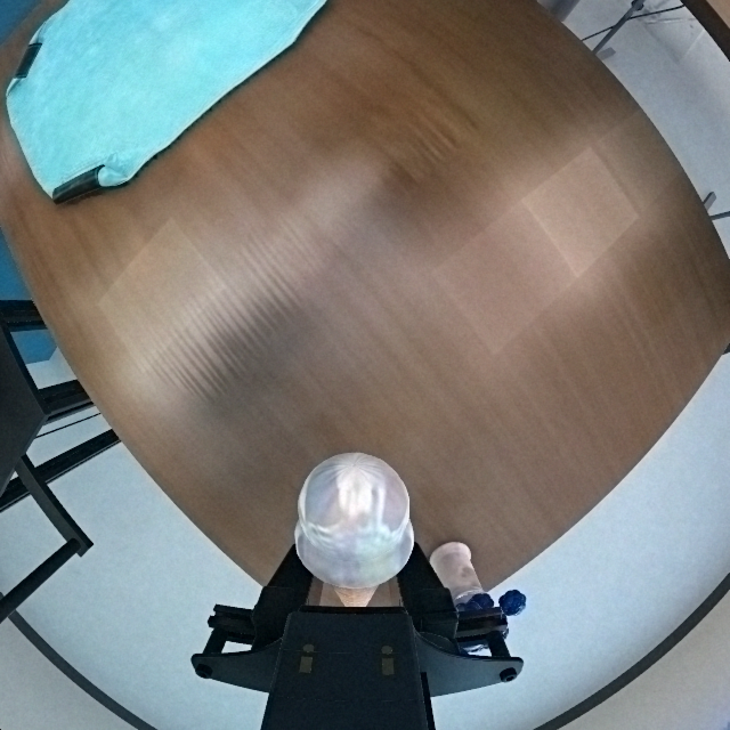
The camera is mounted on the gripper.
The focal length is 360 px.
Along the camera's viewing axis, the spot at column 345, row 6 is 17.1 centimetres out.
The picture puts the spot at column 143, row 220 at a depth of 19.1 centimetres.
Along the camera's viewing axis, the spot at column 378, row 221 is 19.5 centimetres out.
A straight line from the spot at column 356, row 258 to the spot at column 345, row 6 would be 20.2 centimetres long.
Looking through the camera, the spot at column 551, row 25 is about 17.2 centimetres away.
